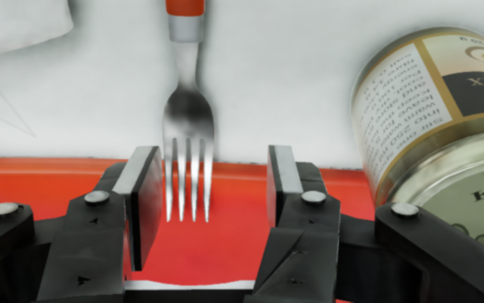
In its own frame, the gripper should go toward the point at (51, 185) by 3 in to the left and 2 in down.
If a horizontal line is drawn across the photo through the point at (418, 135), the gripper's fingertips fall below it.
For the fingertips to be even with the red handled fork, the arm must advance 4 in.
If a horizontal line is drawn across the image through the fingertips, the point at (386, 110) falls above it.
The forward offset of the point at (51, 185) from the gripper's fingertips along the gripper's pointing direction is 4 in.
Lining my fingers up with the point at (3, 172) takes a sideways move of 4 in to the left.
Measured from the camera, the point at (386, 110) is 9 in away.
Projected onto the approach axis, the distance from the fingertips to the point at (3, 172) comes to 4 in.
